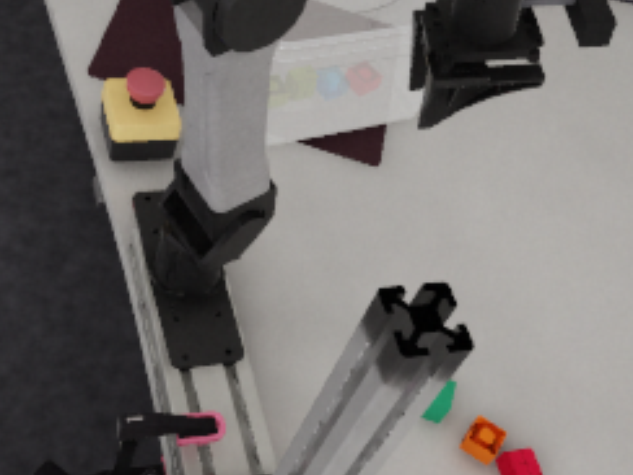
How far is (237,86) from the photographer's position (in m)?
0.688

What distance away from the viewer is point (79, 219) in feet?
6.201

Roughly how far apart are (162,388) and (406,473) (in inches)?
9.44

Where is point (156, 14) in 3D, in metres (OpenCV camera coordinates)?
(-0.193, -0.270, 1.187)

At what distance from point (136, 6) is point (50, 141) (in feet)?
2.850

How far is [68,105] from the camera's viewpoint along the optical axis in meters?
2.060

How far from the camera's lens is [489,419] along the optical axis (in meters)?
0.963

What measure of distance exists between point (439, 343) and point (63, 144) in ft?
5.380

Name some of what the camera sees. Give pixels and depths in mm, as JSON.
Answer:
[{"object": "emergency stop button", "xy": [128, 105], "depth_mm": 1009}]

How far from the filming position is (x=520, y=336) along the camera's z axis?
103.7cm

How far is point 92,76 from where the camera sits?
109.9 centimetres

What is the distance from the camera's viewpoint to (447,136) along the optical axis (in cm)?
119.7

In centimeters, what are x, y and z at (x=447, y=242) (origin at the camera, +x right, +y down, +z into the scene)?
(14.6, 0.6, 109.1)

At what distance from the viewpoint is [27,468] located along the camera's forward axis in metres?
1.567
